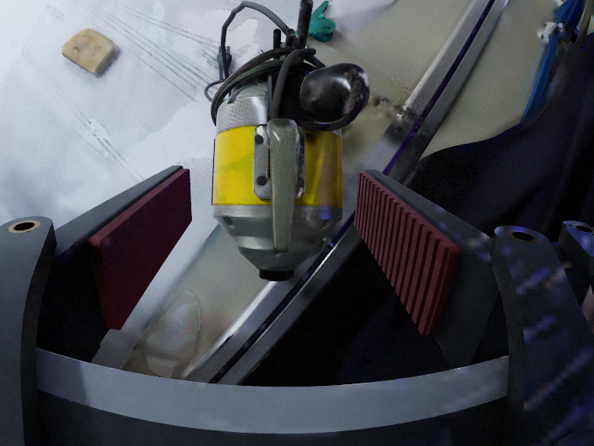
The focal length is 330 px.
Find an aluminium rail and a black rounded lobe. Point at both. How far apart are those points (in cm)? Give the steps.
Aluminium rail: at (269, 314), depth ~ 50.0 cm
Black rounded lobe: at (335, 82), depth ~ 19.4 cm
Gap in the image plane ~ 28.8 cm
Depth gap = 50.0 - 19.4 = 30.6 cm
Total distance = sqrt(gap in the image plane**2 + depth gap**2) = sqrt(28.8**2 + 30.6**2) = 42.0 cm
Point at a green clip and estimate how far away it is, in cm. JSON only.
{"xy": [319, 32], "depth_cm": 54.2}
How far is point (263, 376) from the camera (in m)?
0.49
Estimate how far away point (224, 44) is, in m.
0.34
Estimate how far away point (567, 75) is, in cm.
54.7
